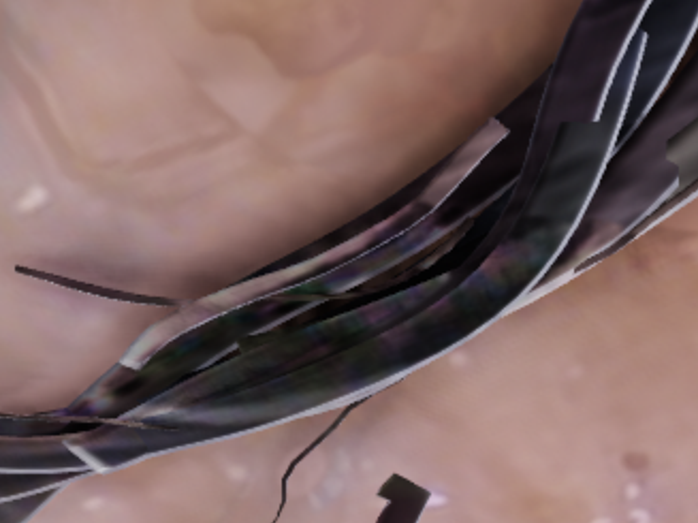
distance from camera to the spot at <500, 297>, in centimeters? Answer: about 18.5 centimeters
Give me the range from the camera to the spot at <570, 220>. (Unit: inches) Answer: about 7.0 inches
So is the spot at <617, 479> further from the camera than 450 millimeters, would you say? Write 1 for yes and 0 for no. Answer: 0
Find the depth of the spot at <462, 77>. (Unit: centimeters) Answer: about 18.8 centimeters
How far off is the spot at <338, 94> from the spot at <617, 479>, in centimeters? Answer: about 11.2 centimeters
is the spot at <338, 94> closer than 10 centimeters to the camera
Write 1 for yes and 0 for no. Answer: 0
